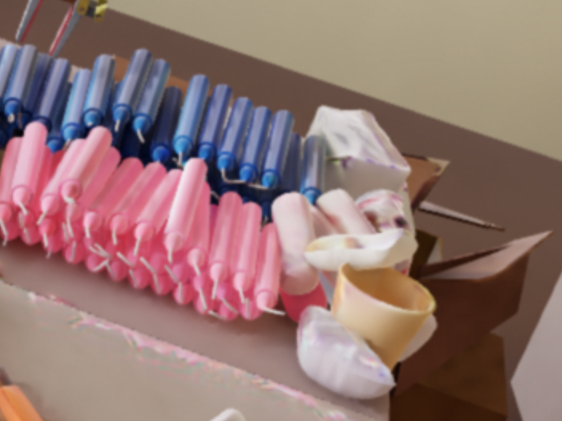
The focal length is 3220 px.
Q: Work out how far the blue candle at (26, 74) is from the camera's viewpoint. (Unit: centimetres)
A: about 343 centimetres
Q: Work out how far the surface at (205, 91) is from the camera's viewpoint. (Unit: centimetres)
A: about 350 centimetres
Q: Work out how far the yellow-tan cup at (361, 308) is from the camera's viewpoint. (Unit: centimetres)
A: about 315 centimetres
Q: Work out how far the white plastic bag at (363, 367) is from the camera's viewpoint. (Unit: centimetres)
A: about 312 centimetres
Q: Work out how far the surface at (208, 295) is from the camera's viewpoint. (Unit: centimetres)
A: about 318 centimetres
Q: Work out how far the surface at (197, 283) is from the camera's viewpoint. (Unit: centimetres)
A: about 316 centimetres
Q: Can you tell how far the surface at (280, 208) is from the camera? (Unit: centimetres)
A: about 330 centimetres
